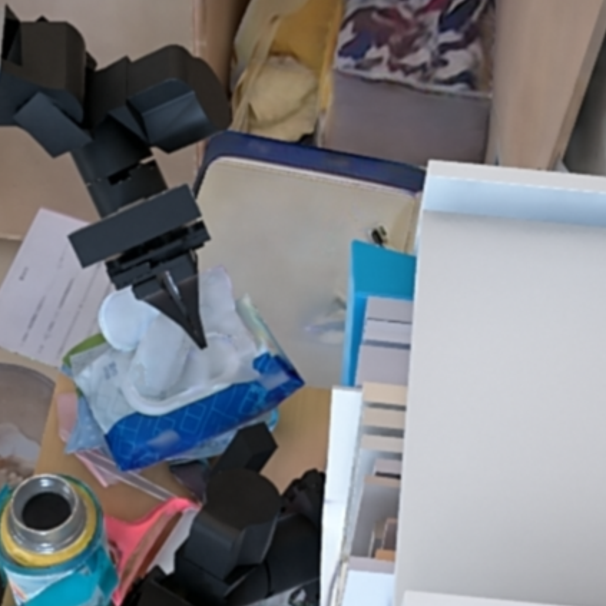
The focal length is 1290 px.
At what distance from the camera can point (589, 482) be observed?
658 millimetres

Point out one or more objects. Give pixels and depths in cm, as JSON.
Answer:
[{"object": "flask", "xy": [47, 555], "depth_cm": 98.8}]

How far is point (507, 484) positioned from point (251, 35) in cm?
153.1

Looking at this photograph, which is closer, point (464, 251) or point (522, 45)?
point (464, 251)

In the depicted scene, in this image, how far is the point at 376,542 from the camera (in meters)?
0.724

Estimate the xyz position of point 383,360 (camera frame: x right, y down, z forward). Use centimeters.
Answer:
(4.7, 3.3, 75.2)

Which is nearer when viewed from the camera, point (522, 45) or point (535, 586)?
point (535, 586)

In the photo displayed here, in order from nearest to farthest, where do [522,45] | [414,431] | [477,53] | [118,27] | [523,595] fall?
1. [523,595]
2. [414,431]
3. [522,45]
4. [118,27]
5. [477,53]

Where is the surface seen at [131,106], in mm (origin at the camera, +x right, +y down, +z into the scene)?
(-121, -138, 925)

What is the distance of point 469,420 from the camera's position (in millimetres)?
677

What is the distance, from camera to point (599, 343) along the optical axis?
2.330ft

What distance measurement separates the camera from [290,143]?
1.553 m

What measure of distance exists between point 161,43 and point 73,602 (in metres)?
1.006

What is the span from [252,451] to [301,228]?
1.622ft

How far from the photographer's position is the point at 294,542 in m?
1.007

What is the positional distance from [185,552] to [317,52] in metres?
1.221

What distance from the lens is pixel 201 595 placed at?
0.954 meters

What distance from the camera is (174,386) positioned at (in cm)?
112.0
